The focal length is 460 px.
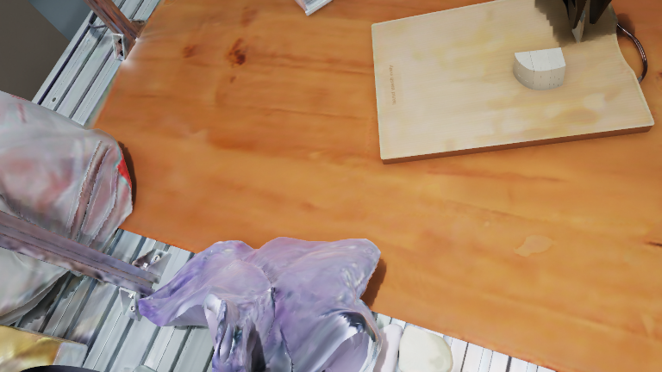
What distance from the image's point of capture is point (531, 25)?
0.64 meters

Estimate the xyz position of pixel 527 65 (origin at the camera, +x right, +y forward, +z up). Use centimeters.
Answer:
(25.1, 58.4, 15.4)

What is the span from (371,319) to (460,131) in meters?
0.29

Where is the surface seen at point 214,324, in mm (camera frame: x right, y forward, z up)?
(-115, 451, -136)

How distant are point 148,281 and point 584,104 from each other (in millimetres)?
619

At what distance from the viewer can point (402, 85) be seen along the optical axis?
0.65 m

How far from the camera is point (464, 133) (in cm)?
60.1

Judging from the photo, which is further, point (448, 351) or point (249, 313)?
point (448, 351)

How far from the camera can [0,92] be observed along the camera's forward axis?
2.138 feet

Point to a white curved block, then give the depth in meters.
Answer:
(545, 65), 0.579 meters

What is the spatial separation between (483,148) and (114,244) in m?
0.55

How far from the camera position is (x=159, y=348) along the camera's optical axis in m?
0.60

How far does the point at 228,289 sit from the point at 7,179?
354mm

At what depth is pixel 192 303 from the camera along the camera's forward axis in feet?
1.60

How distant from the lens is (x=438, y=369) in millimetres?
489

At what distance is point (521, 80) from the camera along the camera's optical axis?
1.989 ft

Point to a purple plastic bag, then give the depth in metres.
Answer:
[312, 282], 0.443 metres

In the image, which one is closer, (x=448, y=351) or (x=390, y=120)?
(x=448, y=351)

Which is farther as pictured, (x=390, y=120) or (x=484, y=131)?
(x=390, y=120)
